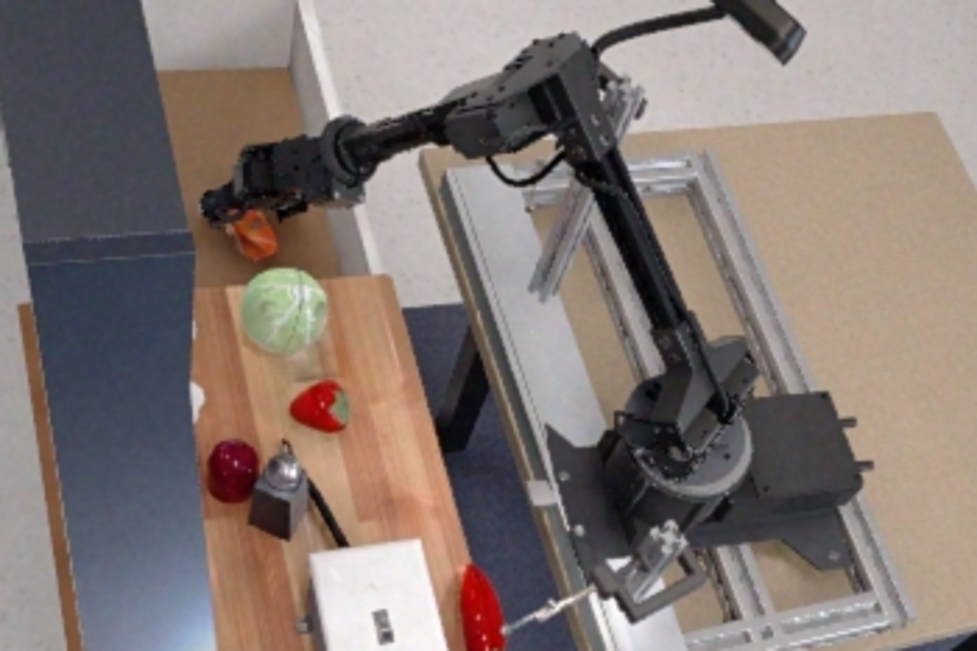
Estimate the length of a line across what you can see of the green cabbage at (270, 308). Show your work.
Real size ≈ 6.0 cm
Opposite edges: (270, 271), (270, 351)
Size in the image = 351 − 271 = 80 px
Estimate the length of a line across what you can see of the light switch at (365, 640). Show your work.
Real size ≈ 8.5 cm
Opposite edges: (318, 650), (440, 627)
Size in the image = √((440 − 318)² + (650 − 627)²) = 124 px
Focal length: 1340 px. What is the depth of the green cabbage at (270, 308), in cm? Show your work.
Distance from the camera = focal length × real size ÷ size in the image = 1340 × 6.0 ÷ 80 = 100.5 cm
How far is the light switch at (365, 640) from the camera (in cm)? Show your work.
Distance from the camera = focal length × real size ÷ size in the image = 1340 × 8.5 ÷ 124 = 91.9 cm
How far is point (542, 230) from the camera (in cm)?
119.1
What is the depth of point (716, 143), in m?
1.294
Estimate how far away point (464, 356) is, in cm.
149.6
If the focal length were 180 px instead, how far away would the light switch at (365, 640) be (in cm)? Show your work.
Distance from the camera = focal length × real size ÷ size in the image = 180 × 8.5 ÷ 124 = 12.3 cm
